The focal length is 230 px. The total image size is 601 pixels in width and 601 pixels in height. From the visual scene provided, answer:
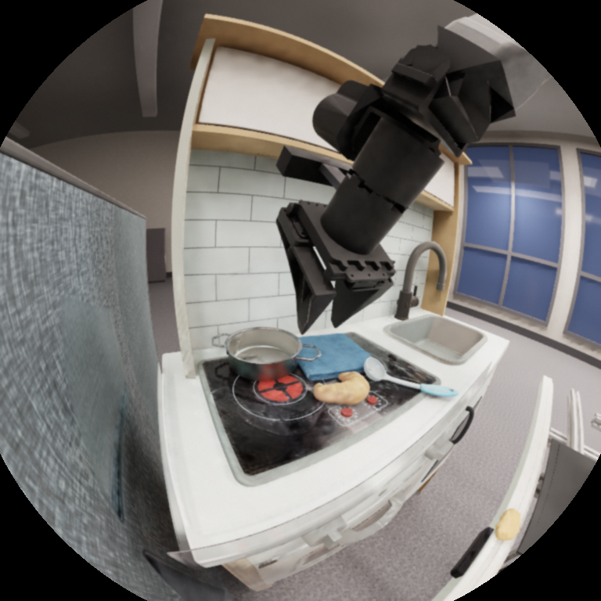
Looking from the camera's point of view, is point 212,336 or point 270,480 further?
point 212,336

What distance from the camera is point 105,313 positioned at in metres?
0.248

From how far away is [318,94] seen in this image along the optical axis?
0.763ft

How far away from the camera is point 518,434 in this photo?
700 millimetres

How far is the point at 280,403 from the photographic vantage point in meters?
0.223

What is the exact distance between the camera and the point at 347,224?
170 millimetres

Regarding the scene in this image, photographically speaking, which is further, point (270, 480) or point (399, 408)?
point (399, 408)

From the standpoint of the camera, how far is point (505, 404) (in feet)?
3.141

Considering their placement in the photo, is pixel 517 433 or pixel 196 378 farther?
pixel 517 433

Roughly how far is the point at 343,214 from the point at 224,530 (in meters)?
0.240

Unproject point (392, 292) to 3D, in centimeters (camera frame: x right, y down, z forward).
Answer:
(21.6, -1.9, 51.7)

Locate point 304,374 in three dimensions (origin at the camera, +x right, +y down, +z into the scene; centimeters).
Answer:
(0.5, 9.2, 27.8)

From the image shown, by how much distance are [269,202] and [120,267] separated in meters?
0.310

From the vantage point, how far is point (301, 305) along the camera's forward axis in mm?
233

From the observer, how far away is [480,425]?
84.9cm

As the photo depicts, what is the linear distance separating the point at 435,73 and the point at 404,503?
3.300ft

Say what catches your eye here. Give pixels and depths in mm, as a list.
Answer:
- ladle [377,371]: 285 mm
- toy oven door [352,532]: 178 mm
- metal pot [246,358]: 303 mm
- tap spout [407,279]: 486 mm
- croissant [355,383]: 226 mm

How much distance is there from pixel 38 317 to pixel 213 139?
0.818ft
